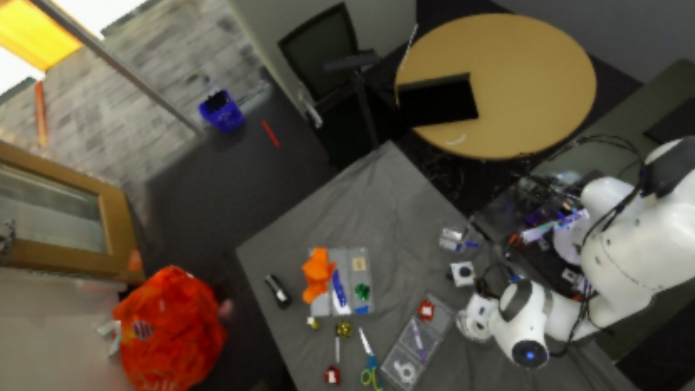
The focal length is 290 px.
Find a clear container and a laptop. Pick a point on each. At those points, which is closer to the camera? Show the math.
Clear container: pixel (323, 306), depth ≈ 112.6 cm
Laptop: pixel (435, 94), depth ≈ 148.6 cm
Depths: 112.6 < 148.6
Answer: clear container
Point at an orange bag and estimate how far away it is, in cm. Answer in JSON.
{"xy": [168, 311], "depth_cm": 177.0}
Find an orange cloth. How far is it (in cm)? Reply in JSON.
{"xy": [321, 274], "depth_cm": 113.1}
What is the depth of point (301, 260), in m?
1.298
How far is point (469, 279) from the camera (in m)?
1.062
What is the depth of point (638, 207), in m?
0.690
